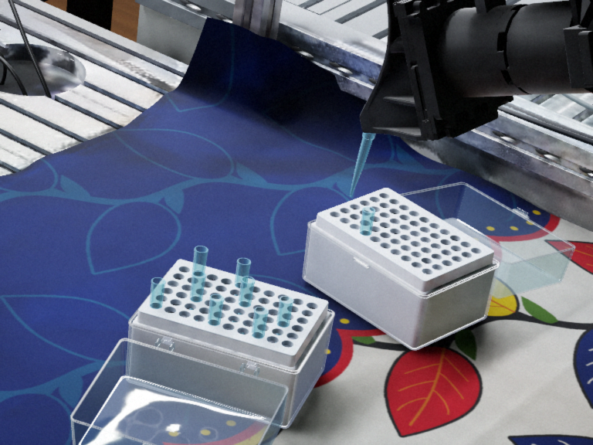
In the real scene, the spot at (555, 182) and the white pipette tip holder @ (463, 246) are separated by 0.2 m, point to point.
Measured point to point, the spot at (269, 294) and the spot at (466, 157) are 0.4 m apart.
The straight-line distance between the spot at (514, 133) and the spot at (425, 12) is 0.4 m.
The depth of the white pipette tip holder @ (463, 246) is 1.5 m.
The spot at (32, 9) lies at a distance from the spot at (457, 34) of about 0.7 m.
The spot at (32, 9) is at a depth of 1.9 m.
From the look of it, the spot at (555, 182) is 1.6 m from the camera.
The spot at (457, 34) sits 1.3 m from the camera.
